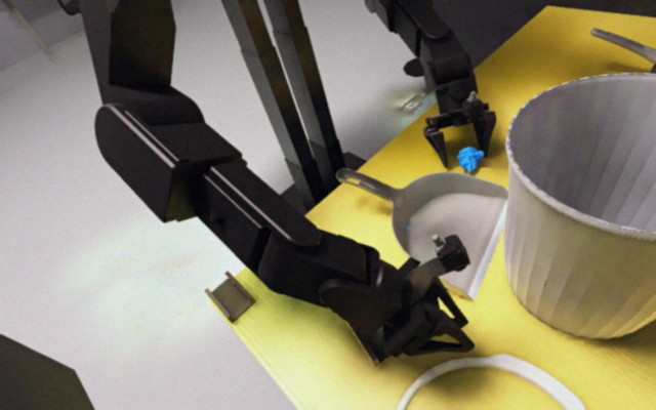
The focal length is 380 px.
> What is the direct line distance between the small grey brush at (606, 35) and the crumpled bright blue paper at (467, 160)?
Approx. 0.392 m
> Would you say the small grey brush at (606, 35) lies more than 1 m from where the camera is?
No
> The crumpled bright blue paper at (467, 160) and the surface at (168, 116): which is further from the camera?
The crumpled bright blue paper at (467, 160)
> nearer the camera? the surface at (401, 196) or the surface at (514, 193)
The surface at (514, 193)
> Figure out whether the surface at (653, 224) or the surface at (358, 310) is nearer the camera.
The surface at (358, 310)
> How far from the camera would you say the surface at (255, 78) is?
Approx. 0.883 m
